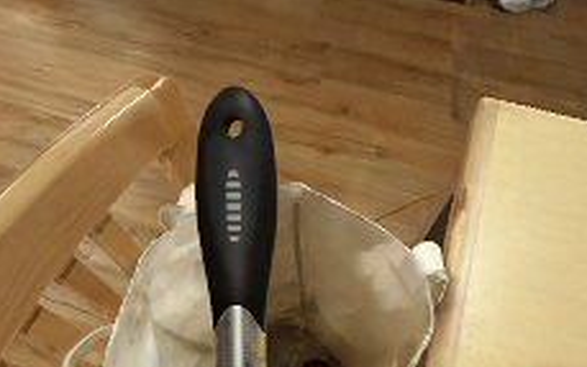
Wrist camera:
Operator: Find the depth of the point at (265,78).
Robot: 1.59m.
Operator: Find the depth of the point at (285,91).
Robot: 1.56m.
Operator: Find the depth of the point at (19,78).
Robot: 1.57m.
